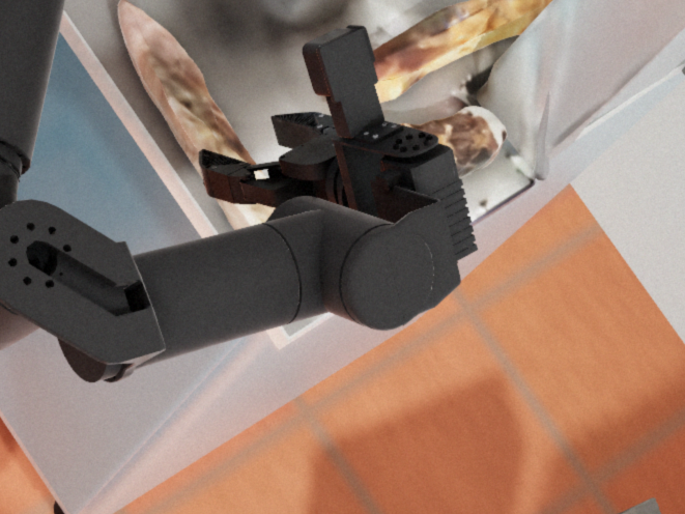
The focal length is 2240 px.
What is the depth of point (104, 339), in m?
1.43
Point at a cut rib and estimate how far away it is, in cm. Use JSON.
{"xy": [181, 75], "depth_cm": 189.8}
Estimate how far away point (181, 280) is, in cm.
151.1
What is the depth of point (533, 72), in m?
1.96
